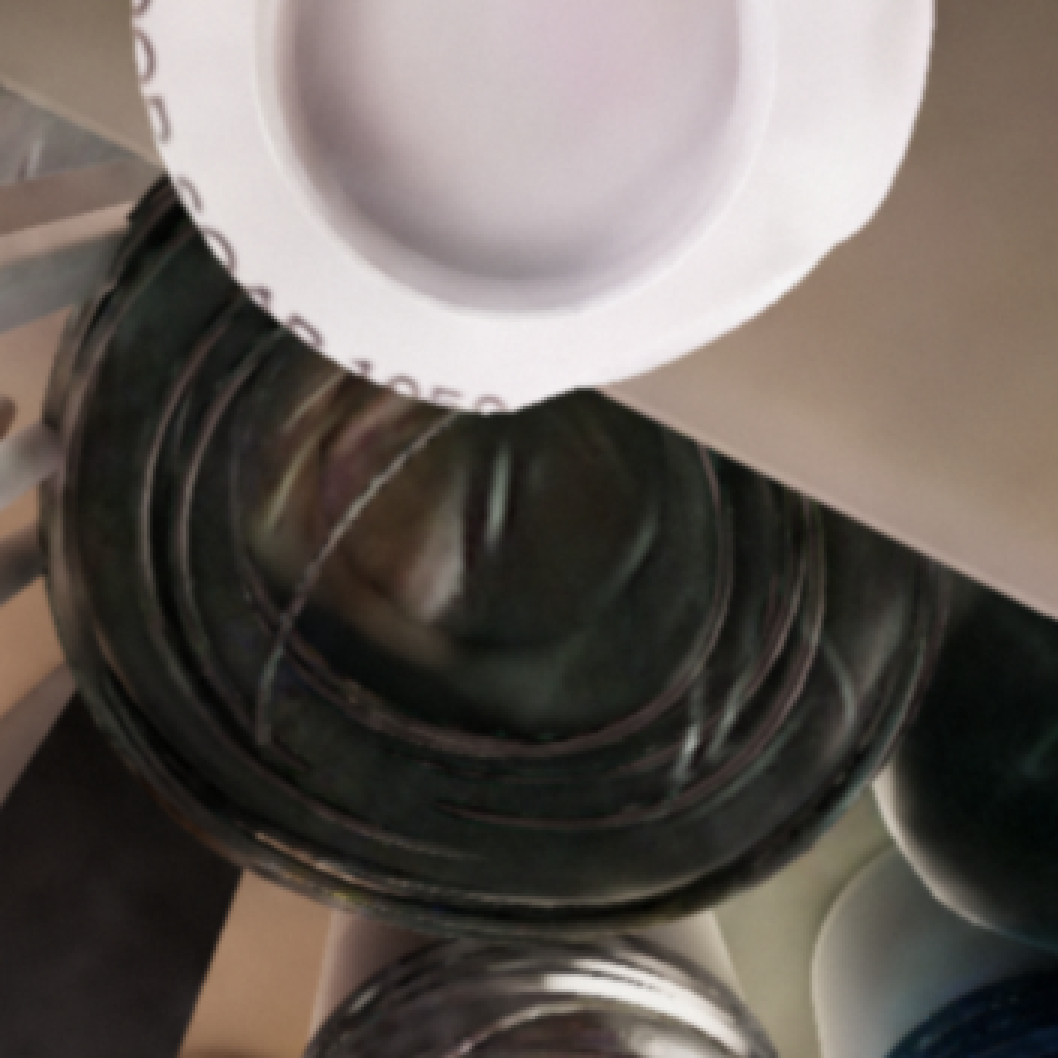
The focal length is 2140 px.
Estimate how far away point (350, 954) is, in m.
1.249
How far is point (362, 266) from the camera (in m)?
0.186
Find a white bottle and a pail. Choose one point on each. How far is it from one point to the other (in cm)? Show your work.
White bottle: at (527, 100), depth ≈ 19.1 cm
Pail: at (719, 1008), depth ≈ 115.8 cm
Gap in the image plane ≈ 24.2 cm
Depth gap = 115.8 − 19.1 = 96.7 cm
Distance = √(gap in the image plane² + depth gap²) = √(24.2² + 96.7²) = 99.7 cm
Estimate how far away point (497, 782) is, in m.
1.056
